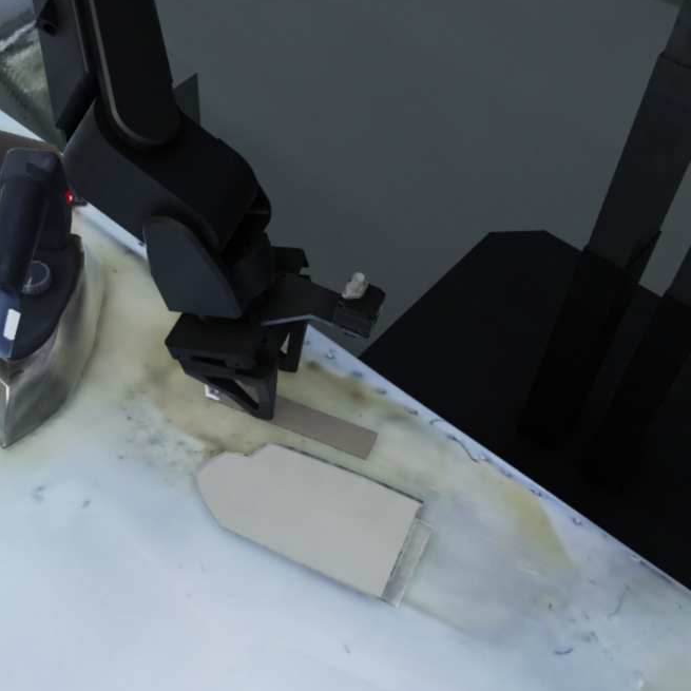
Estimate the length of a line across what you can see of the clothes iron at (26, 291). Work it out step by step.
Real size ≈ 20.0 cm
Edges: (6, 153), (45, 421)
Apparent size = √((45 - 6)² + (421 - 153)²) = 271 px
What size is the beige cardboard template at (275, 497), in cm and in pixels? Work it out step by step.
Real size ≈ 14.8 cm
Edges: (205, 467), (400, 550)
Apparent size = √((400 - 205)² + (550 - 467)²) = 212 px
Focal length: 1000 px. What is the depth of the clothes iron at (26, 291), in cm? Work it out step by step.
Depth = focal length · real size / apparent size = 1000 · 20.0 / 271 = 73.8 cm
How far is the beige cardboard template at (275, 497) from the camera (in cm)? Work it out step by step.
Depth = focal length · real size / apparent size = 1000 · 14.8 / 212 = 69.8 cm
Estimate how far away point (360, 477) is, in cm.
71.7
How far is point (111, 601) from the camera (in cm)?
65.7
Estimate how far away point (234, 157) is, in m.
0.62
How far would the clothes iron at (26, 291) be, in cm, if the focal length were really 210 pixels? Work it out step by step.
Depth = focal length · real size / apparent size = 210 · 20.0 / 271 = 15.5 cm
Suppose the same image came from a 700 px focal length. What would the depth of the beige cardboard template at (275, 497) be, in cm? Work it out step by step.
Depth = focal length · real size / apparent size = 700 · 14.8 / 212 = 48.9 cm
